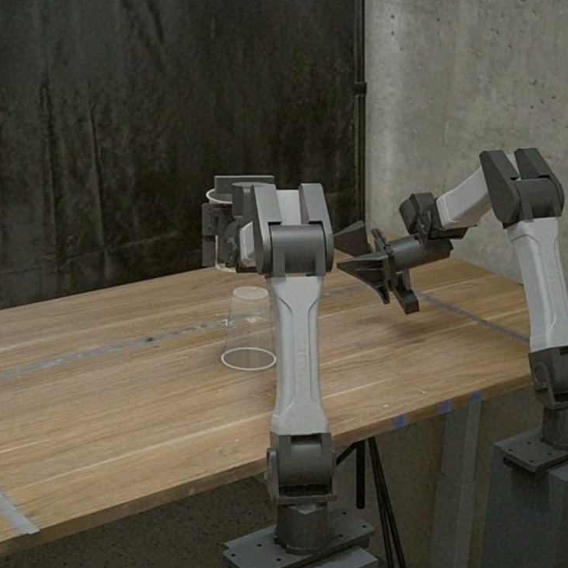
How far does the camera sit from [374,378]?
2074mm

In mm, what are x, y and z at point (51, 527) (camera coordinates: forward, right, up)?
(1602, -302, -317)

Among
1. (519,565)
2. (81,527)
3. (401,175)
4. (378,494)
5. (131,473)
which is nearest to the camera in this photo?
(81,527)

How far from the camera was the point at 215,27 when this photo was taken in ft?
8.035

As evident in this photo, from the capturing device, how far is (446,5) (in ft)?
8.522

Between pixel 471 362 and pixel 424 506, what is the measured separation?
0.857m

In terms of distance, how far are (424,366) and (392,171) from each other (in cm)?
79.7

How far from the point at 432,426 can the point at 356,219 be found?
1.670 feet

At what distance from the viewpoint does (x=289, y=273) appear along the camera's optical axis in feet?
5.055

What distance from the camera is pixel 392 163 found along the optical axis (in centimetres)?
281.3

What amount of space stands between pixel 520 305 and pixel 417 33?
0.661m

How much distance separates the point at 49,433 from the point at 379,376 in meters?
0.570

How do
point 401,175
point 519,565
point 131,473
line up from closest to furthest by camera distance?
point 131,473 → point 519,565 → point 401,175

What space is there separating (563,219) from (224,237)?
817 millimetres

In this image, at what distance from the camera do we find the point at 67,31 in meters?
2.230

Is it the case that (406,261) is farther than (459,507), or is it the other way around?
(459,507)

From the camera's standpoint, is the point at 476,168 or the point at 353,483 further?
the point at 353,483

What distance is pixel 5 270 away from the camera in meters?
2.280

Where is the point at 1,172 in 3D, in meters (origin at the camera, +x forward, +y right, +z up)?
(2.232, -0.511, 0.202)

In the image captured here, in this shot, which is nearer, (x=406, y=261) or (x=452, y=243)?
(x=406, y=261)

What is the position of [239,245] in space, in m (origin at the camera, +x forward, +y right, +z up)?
(1.765, -0.064, 0.055)

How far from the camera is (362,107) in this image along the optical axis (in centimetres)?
275.5

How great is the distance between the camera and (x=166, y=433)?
185.7 cm
